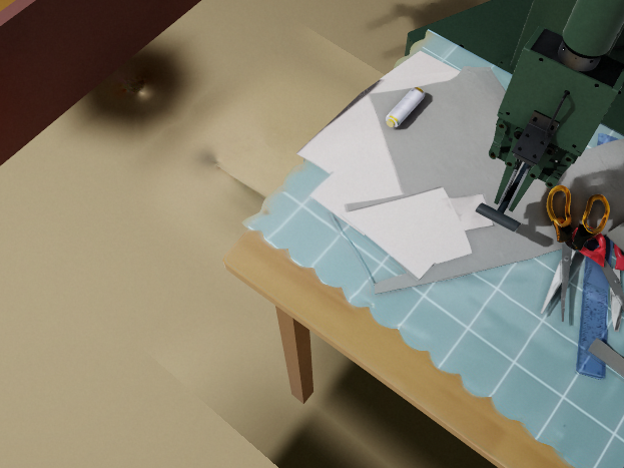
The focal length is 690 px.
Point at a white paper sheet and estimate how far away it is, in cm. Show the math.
Position in the image: (390, 225)
Edges: (392, 201), (425, 271)
Size in the image = √((425 - 392)² + (271 - 201)²) = 77 px
True size ≈ 9.9 cm
Distance = focal length × true size / size in the image = 690 × 9.9 / 77 = 88.7 cm
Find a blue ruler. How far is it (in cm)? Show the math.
Position in the image: (589, 319)
Edges: (590, 376), (599, 264)
Size in the image = √((599 - 590)² + (376 - 264)²) = 112 px
True size ≈ 13.6 cm
Distance = focal length × true size / size in the image = 690 × 13.6 / 112 = 83.8 cm
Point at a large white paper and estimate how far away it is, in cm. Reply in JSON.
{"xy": [358, 125], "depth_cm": 91.2}
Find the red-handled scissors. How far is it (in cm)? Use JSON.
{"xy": [596, 255], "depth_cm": 81.6}
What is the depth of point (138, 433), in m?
1.495
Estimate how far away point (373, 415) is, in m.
1.524
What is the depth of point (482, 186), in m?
0.869
